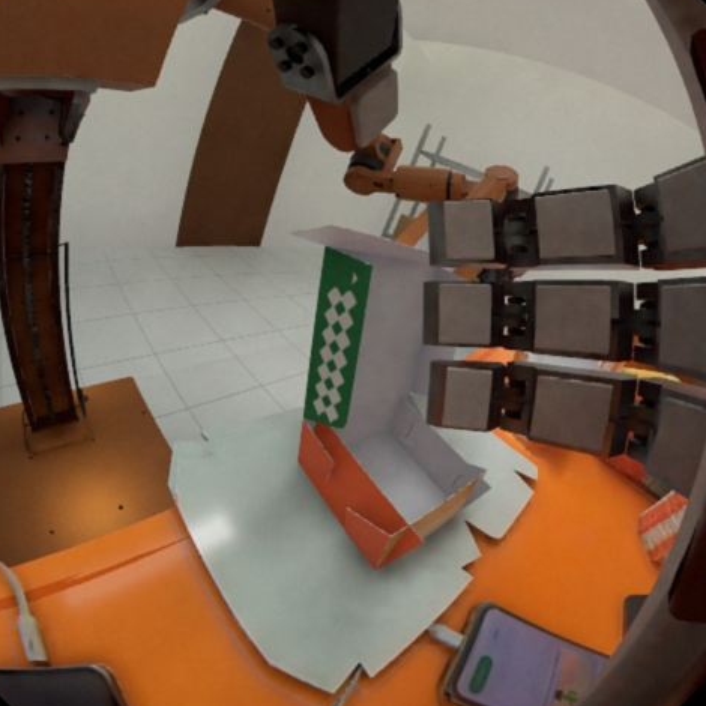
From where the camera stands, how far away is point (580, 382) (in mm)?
111

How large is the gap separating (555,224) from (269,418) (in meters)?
0.24

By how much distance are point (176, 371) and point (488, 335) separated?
5.219ft

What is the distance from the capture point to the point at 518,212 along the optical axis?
5.09 inches

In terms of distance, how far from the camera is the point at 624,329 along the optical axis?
10.2cm

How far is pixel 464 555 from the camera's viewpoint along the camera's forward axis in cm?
21.2

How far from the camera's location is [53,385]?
0.60 m

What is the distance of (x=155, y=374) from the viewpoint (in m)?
1.38

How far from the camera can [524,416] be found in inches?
5.35

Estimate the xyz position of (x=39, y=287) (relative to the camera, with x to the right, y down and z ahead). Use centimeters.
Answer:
(-63.1, -12.6, 47.2)

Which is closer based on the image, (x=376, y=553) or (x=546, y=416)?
(x=546, y=416)

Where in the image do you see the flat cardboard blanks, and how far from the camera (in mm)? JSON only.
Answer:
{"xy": [274, 574], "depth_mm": 161}

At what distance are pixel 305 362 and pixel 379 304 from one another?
1717 mm

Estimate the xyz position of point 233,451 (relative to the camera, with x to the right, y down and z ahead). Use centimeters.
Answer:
(-8.4, 7.0, 22.4)

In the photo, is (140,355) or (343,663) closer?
(343,663)

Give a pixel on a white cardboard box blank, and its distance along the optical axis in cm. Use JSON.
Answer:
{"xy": [389, 472], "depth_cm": 26.0}

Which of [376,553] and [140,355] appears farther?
[140,355]

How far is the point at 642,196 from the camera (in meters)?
0.09

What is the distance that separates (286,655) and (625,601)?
31.6 cm

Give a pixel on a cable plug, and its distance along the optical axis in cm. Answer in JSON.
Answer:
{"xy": [437, 633], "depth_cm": 15.5}
